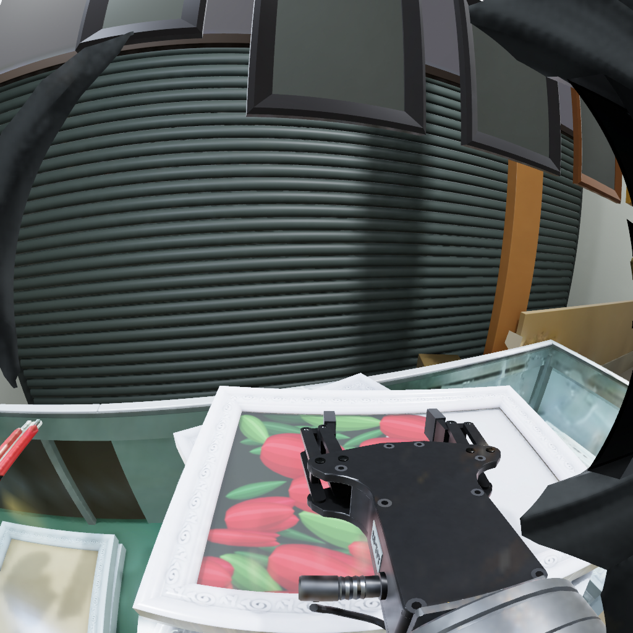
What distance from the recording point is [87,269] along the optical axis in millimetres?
1593

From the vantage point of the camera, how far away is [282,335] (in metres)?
2.059

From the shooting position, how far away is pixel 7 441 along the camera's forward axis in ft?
0.846

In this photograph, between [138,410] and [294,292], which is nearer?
[138,410]

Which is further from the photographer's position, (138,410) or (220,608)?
(138,410)

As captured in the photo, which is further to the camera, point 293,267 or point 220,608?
point 293,267

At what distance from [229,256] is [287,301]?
44.5cm

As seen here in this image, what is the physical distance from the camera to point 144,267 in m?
1.691

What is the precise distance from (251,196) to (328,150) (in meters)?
0.529

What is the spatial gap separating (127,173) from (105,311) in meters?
0.815

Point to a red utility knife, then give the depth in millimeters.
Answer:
(10,454), 241 millimeters

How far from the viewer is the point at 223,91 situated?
147.4 cm

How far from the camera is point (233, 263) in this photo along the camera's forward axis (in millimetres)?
1829

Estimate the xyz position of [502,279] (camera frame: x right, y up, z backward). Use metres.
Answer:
(0.722, 0.145, -1.129)

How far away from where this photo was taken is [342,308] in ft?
6.930

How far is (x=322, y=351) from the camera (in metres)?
2.183

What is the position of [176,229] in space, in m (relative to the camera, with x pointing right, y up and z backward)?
(-0.777, 0.482, -1.671)

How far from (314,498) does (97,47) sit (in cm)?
15.1
